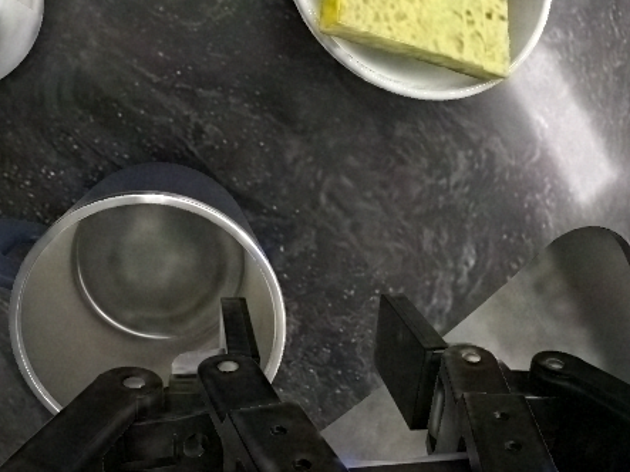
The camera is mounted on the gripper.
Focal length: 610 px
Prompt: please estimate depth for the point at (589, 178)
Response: 319 millimetres or so.

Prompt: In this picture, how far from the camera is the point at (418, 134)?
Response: About 293 millimetres from the camera.

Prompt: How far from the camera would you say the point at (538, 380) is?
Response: The point at (538, 380) sits about 121 millimetres away.

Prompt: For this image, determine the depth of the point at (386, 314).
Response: The depth is 163 millimetres.

